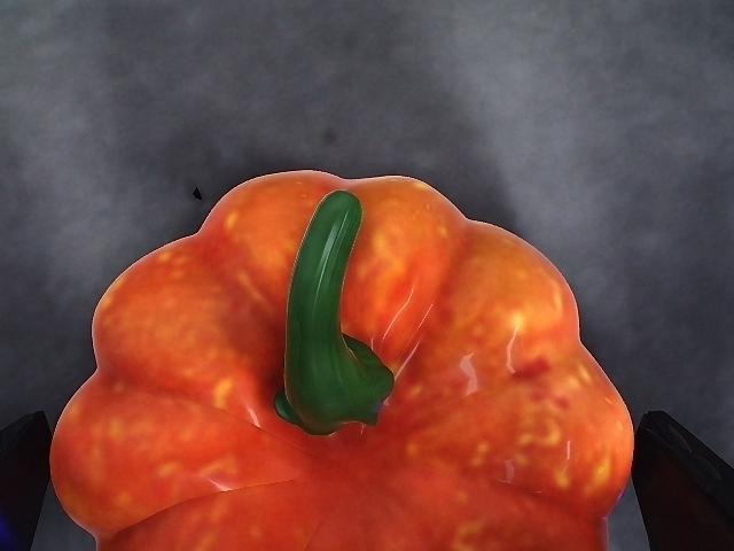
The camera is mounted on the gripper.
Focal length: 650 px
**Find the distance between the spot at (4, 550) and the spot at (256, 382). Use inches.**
Best guess: 1.7 inches.

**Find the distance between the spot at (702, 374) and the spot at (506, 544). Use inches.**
Best guess: 2.9 inches.

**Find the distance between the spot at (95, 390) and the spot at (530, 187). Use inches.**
Best guess: 3.4 inches.

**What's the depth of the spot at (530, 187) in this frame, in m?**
Its depth is about 0.128 metres.

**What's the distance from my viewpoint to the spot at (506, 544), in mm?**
Depth: 73 millimetres.

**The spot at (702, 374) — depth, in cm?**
The depth is 12.7 centimetres.

